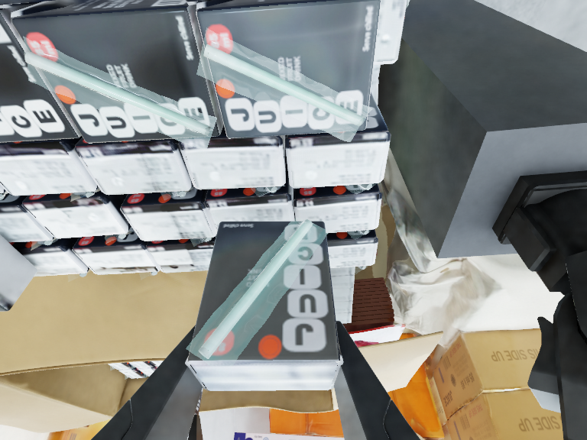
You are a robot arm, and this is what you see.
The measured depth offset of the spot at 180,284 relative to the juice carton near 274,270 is 19.3 cm.
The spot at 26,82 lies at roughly 11.4 cm from the camera.
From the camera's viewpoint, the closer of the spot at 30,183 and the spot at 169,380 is the spot at 169,380.
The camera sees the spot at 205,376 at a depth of 10.0 cm.
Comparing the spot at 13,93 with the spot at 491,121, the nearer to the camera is the spot at 13,93.
